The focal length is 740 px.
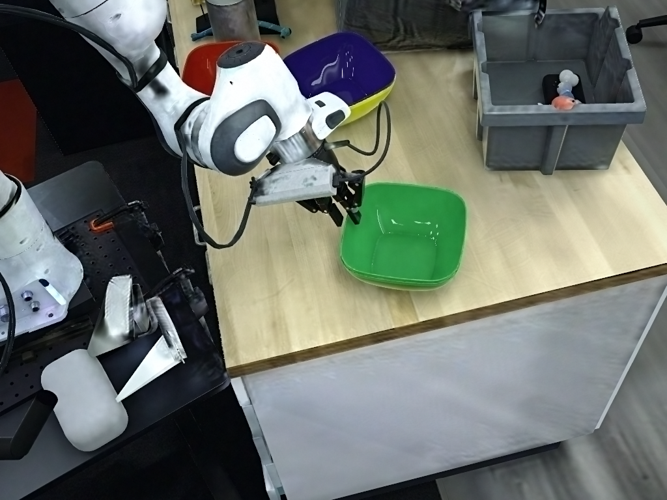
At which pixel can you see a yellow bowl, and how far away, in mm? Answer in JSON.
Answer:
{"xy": [365, 108], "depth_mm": 1435}

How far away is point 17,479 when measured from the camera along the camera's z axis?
1.110 metres

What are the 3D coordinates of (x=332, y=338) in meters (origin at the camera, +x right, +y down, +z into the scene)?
(-0.002, 0.143, 1.190)

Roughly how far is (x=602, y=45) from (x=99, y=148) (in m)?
1.960

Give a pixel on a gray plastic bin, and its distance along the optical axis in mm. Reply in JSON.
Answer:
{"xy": [505, 68], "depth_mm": 1539}

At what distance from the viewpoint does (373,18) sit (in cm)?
150.6

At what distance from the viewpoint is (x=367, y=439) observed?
62.26 inches

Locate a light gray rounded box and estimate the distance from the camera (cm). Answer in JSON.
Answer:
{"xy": [82, 375], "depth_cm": 111.8}

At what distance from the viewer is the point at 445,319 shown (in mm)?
1211

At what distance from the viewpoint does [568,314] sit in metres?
1.349

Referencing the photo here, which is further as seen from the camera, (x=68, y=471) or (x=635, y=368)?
(x=635, y=368)

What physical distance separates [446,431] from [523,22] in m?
0.890

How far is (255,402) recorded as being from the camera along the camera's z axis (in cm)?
133.9

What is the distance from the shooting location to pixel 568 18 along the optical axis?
147.3 cm

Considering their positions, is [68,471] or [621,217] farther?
[621,217]

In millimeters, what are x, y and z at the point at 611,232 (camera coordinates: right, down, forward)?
(483, -31, 1278)

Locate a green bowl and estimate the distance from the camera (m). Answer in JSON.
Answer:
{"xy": [398, 246], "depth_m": 1.277}

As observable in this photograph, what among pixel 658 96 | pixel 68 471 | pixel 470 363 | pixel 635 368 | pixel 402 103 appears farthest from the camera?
pixel 658 96

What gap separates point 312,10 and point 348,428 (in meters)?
0.964

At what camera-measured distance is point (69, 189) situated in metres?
1.467

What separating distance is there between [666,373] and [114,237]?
1550 mm
